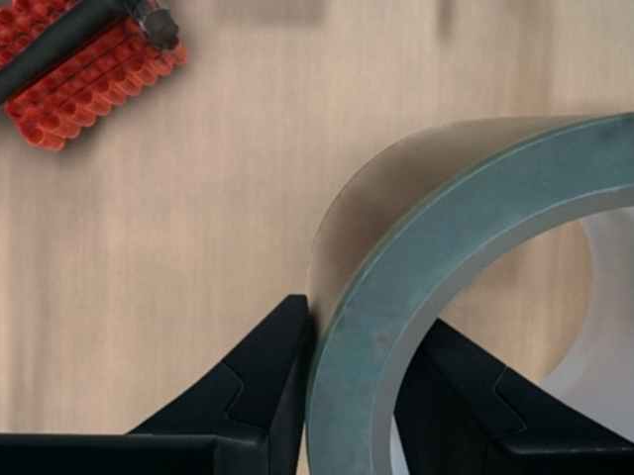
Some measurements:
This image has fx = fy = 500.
point (502, 385) z-depth: 2.7 inches
point (405, 452) depth from viewpoint: 3.5 inches
lens-to-point (369, 384) distance: 3.0 inches
point (619, 407) distance to camera: 5.4 inches
line length point (456, 273) to point (369, 384): 0.9 inches
point (450, 228) / point (529, 178) distance: 0.5 inches
